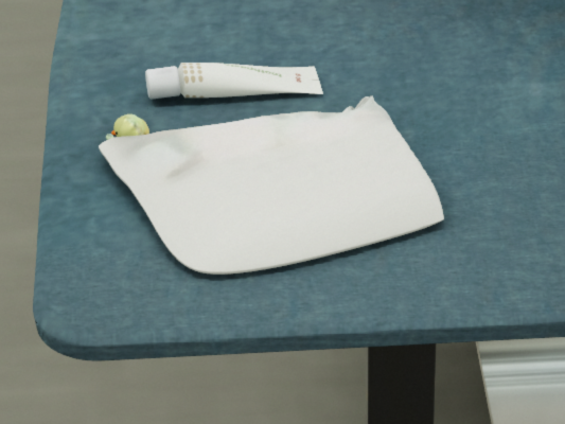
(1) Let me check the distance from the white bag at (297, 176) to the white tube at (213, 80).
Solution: 0.20 m
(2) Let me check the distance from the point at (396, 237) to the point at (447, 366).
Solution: 1.01 m
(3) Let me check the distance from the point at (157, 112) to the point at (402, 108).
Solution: 0.26 m
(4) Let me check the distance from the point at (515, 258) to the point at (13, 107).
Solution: 1.70 m
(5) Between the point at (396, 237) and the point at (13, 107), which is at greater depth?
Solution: the point at (13, 107)
